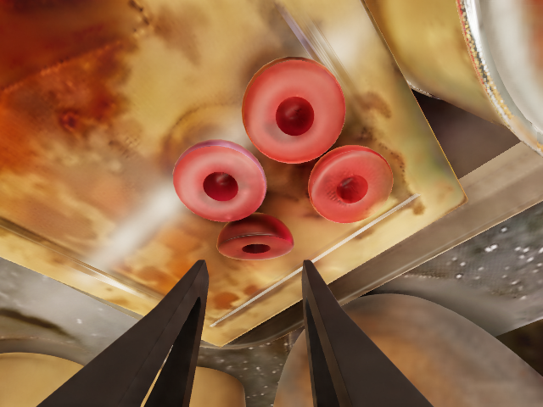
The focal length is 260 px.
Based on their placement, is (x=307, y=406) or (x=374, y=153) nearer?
(x=374, y=153)

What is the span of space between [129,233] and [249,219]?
6.4cm

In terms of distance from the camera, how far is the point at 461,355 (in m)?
0.137

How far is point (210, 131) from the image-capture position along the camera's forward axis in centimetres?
10.4

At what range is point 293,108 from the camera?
0.312ft

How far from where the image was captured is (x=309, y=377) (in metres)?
0.157

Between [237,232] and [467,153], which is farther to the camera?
[467,153]

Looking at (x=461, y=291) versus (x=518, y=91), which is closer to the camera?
(x=518, y=91)

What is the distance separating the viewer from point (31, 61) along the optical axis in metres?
0.086

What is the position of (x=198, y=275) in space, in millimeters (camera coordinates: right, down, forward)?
(-29, 28, 103)

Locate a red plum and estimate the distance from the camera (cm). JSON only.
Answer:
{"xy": [229, 172], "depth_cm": 9.7}

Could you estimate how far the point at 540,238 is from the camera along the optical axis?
190mm

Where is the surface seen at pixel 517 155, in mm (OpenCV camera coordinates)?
(140, -27, 150)

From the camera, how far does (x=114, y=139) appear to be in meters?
0.103

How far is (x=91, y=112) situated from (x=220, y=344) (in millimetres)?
175

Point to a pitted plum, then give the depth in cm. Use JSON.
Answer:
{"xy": [258, 228], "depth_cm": 10.7}

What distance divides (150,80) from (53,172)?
5.8cm

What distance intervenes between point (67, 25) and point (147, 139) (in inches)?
1.56

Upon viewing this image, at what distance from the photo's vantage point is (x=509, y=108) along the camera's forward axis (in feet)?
0.184
